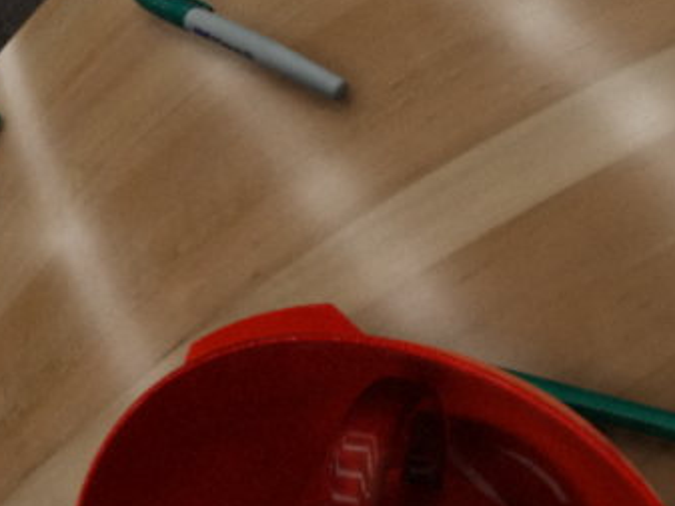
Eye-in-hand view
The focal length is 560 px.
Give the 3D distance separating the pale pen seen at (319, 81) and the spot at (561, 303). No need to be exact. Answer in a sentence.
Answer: I get 11 centimeters.
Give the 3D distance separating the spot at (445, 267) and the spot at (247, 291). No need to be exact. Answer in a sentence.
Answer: I get 7 centimeters.
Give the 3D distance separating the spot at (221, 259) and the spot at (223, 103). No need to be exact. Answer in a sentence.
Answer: I get 6 centimeters.
